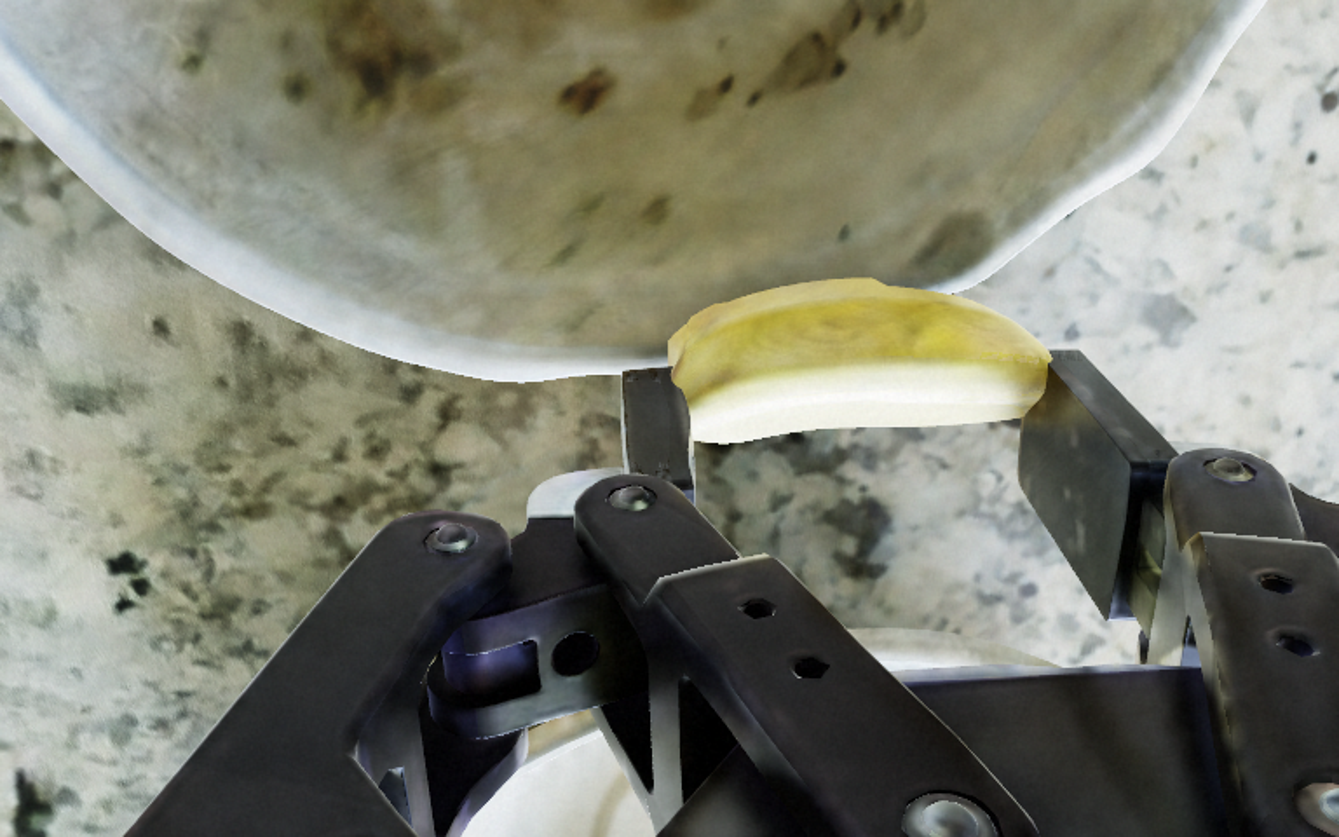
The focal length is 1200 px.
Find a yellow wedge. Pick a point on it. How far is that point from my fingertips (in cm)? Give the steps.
Where the fingertips would meet: at (844, 418), depth ≈ 17.5 cm
Yellow wedge: at (916, 346), depth ≈ 15.6 cm
Forward = object depth − fingertip depth = 15.6 − 17.5 = -1.9 cm
Right of the fingertips ≈ 0.7 cm
Down from the fingertips ≈ -0.9 cm
Total distance = √(forward² + right² + down²) = √((-1.9)² + 0.7² + (-0.9)²) = 2.2 cm
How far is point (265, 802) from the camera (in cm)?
8.5
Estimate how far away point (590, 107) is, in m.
0.217
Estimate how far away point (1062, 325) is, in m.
0.253
